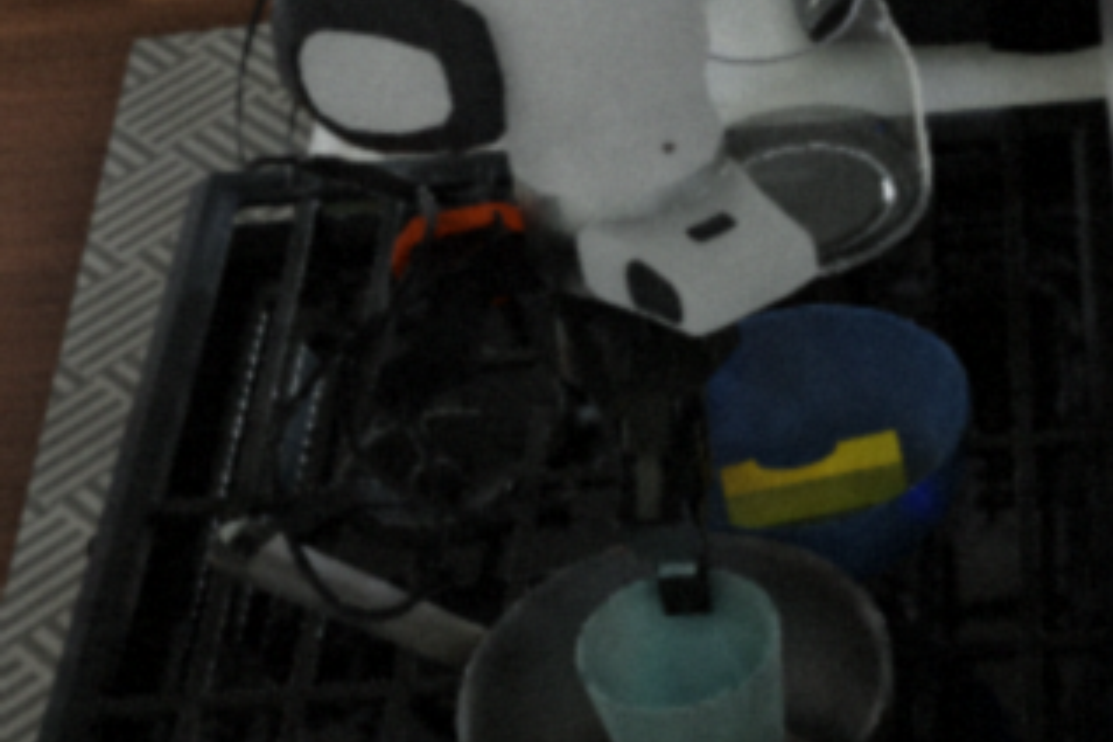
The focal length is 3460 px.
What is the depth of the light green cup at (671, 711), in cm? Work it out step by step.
Physical size ≈ 7.8 cm
Endpoints: (613, 738), (780, 663)
Apparent size = sqrt((780 - 613)^2 + (738 - 663)^2) = 183 px
Distance from the camera = focal length * physical size / apparent size = 3460 * 7.8 / 183 = 147.5 cm
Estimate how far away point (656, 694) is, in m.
1.545
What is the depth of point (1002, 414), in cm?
187.8
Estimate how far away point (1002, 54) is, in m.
2.097
